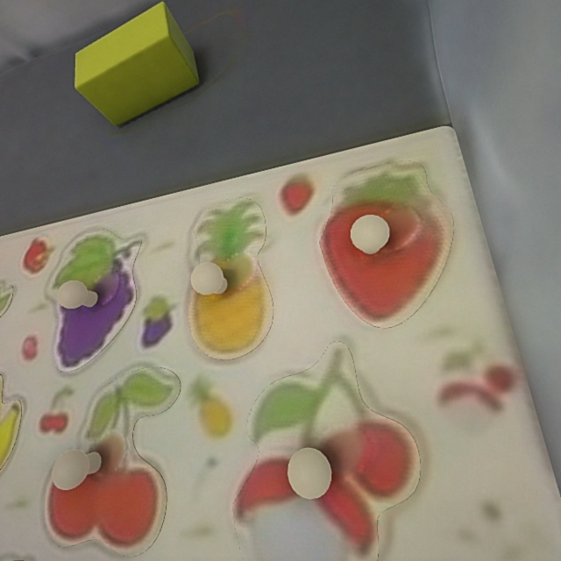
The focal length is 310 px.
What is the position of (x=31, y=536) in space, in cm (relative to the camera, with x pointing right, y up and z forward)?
(-9.4, -9.7, 11.7)

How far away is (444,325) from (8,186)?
10.30 inches

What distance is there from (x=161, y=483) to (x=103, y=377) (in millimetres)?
48

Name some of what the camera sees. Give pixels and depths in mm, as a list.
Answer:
- cherries (124, 495): 111 mm
- red white fruit (333, 515): 90 mm
- toy strawberry (393, 240): 108 mm
- yellow block (152, 71): 159 mm
- toy pineapple (231, 323): 117 mm
- fruit peg puzzle board (497, 502): 80 mm

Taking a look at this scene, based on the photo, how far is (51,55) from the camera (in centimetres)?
23.3

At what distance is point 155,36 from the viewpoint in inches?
5.83

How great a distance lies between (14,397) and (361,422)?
0.497 ft

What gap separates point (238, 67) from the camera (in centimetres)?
16.7

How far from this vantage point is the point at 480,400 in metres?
0.09

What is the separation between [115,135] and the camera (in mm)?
182

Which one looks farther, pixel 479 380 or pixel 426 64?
pixel 426 64

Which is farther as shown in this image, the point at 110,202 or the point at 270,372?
the point at 110,202

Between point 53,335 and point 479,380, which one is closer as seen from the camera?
point 479,380

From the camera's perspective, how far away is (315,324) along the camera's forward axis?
0.353 feet

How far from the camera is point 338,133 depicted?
0.14 meters

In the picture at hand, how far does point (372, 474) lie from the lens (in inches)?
3.54

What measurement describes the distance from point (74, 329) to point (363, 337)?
0.13m

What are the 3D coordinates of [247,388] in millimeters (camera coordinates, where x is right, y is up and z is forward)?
(-12, -38, 108)
